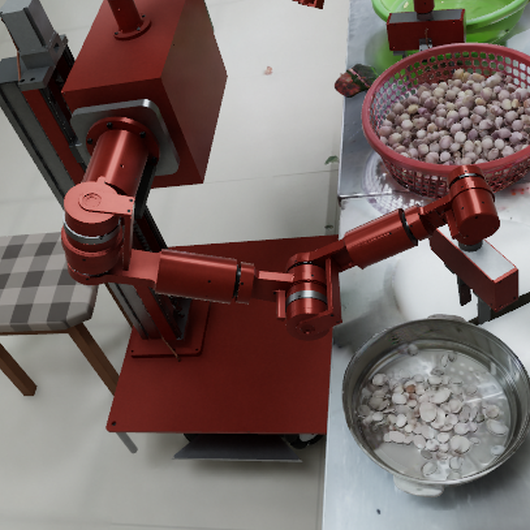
<question>How wide is the steel pot? Give it in feet.</question>
<answer>That'd be about 0.9 feet.</answer>
<question>which one is more distant the low seat or the steel pot</question>
<answer>My answer is the low seat.</answer>
<question>Give an estimate of the distance between the low seat @ column 13, row 279 and the red plastic basket @ column 395, row 159. Give it in feet.</question>
<answer>approx 3.5 feet</answer>
